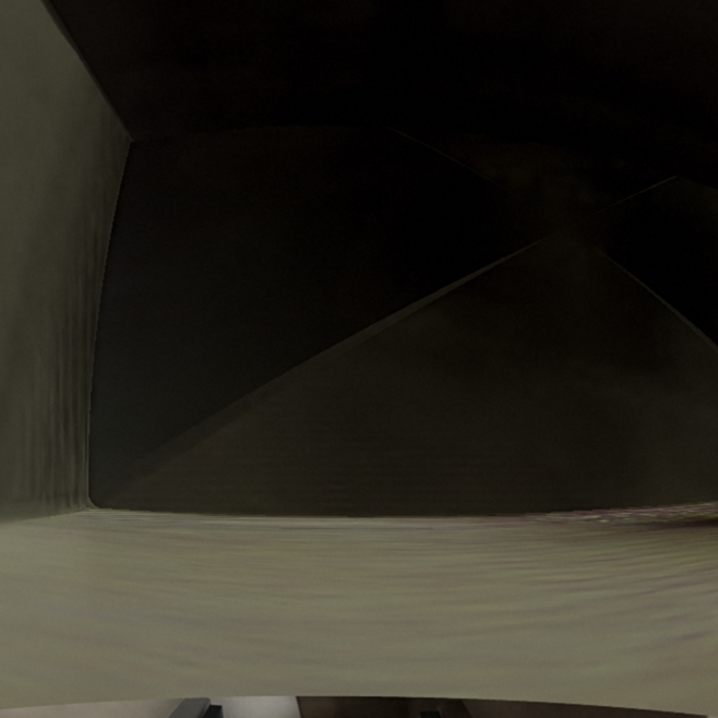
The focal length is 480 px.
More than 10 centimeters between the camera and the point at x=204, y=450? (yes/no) No.
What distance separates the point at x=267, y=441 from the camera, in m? Maybe 0.080 meters.
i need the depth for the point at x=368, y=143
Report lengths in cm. Around 9.4 centimeters.
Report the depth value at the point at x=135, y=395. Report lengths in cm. Somewhere near 8.0 centimeters.
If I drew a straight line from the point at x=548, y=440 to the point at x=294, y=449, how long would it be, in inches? Estimated: 1.8 inches.
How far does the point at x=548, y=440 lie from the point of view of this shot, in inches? Close to 3.2 inches.
